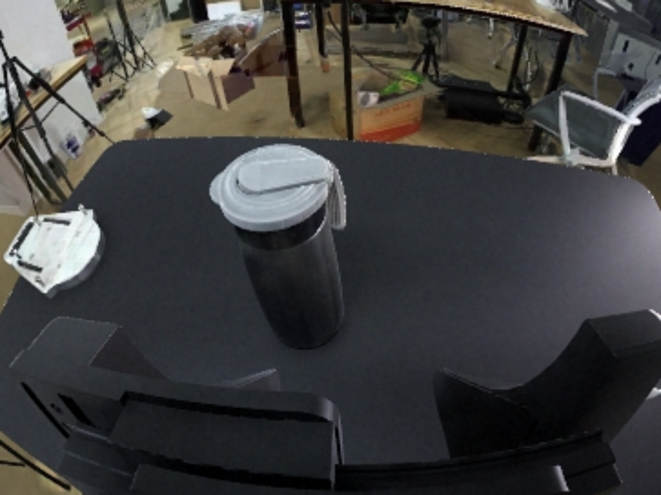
### Tell me the distance from the viewpoint to the dark cylindrical container at (306,264). Report lengths in cm. No need to be exact.
29 cm

### Tell me the distance from the viewpoint to the light grey lid. Report lengths in cm. No need to be exact.
25 cm

### Tell me the distance from the viewpoint to the surface at (394,208). Report lengths in cm. No need to be exact.
55 cm

### Tell me the distance from the viewpoint to the surface at (425,242). Report lengths in cm. No need to be exact.
51 cm

### Tell me the distance from the viewpoint to the surface at (146,292). Report lengths in cm. No need to be exact.
46 cm

### Relative to the claw's center line in the wrist camera, how far up or down is the light grey lid in cm? No need to be exact.
Up: 5 cm

